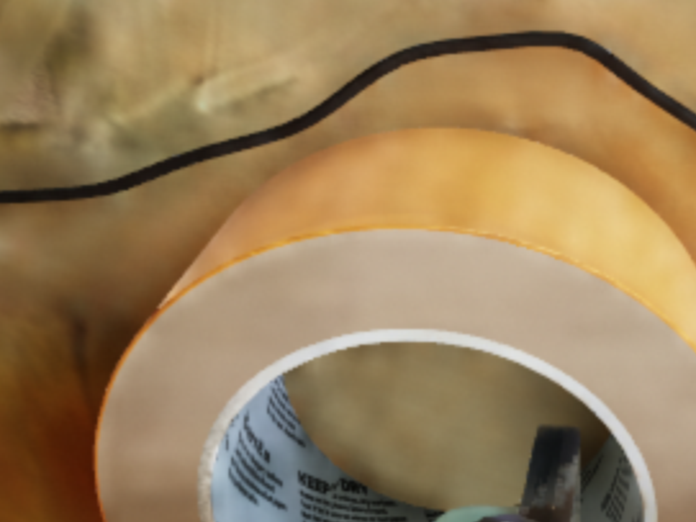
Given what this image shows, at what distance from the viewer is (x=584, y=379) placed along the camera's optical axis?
0.152 metres

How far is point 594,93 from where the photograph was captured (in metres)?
0.181

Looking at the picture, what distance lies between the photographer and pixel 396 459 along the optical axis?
227 mm

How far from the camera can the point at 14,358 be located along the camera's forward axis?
0.234 metres

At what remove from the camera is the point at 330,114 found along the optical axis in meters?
0.191

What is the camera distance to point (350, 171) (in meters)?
0.174

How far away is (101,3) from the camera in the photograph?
19.4cm

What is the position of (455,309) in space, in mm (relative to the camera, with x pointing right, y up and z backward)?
(17, -8, -151)

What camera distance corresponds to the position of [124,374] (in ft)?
0.552

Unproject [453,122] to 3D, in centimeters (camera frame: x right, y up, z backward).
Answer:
(2.1, 2.7, -18.9)

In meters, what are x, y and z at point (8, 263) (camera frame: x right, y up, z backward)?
(-0.070, -0.001, -0.223)

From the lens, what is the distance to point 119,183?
20.6cm

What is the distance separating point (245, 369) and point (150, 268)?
0.199ft

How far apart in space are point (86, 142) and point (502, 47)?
3.34 inches
